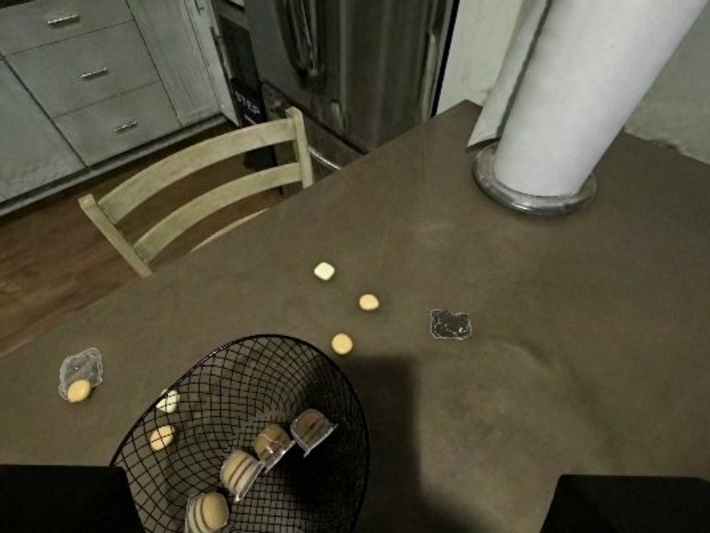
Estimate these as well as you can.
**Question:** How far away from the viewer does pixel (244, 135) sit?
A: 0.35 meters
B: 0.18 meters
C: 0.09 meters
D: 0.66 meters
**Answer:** D

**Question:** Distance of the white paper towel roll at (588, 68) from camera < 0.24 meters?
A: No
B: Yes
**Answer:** A

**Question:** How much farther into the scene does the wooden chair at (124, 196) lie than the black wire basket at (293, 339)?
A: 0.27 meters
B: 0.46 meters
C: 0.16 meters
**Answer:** A

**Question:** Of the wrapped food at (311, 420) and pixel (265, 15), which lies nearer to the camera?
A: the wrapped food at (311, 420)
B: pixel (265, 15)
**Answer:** A

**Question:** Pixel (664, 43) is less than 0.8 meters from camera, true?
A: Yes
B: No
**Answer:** A

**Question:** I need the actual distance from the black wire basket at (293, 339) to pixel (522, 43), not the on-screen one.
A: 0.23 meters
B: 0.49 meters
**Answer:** B

